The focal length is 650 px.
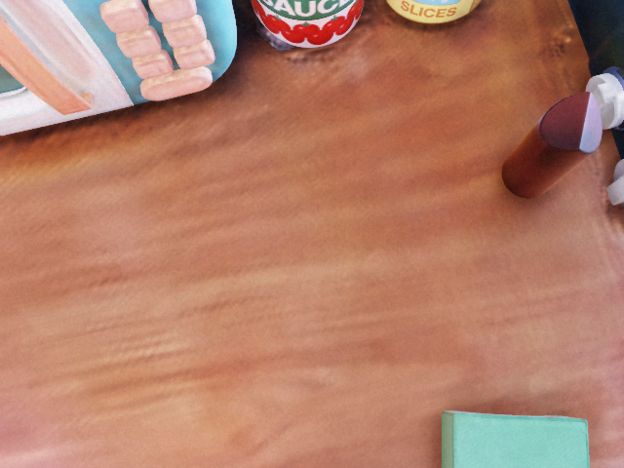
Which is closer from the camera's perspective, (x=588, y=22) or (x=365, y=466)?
(x=365, y=466)

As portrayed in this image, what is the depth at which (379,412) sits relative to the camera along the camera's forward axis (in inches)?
13.01

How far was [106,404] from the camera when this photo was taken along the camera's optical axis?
0.33m

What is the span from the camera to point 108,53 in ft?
1.00

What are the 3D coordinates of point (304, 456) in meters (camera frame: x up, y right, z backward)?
(-0.112, -0.004, -0.326)

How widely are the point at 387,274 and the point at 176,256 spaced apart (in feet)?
0.37

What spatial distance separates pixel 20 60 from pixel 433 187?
8.36 inches

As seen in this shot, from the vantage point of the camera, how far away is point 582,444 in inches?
11.68

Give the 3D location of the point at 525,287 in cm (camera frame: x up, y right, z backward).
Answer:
(-2.8, 11.3, -34.4)

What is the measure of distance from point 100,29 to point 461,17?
20.4cm

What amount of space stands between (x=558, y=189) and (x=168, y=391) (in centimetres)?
23.5

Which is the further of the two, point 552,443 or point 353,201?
point 353,201

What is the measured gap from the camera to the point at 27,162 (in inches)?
14.24

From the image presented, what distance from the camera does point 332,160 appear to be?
36.0 centimetres

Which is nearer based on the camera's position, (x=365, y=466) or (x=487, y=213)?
(x=365, y=466)

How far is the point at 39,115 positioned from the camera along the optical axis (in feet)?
1.14

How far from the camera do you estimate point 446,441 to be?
314mm
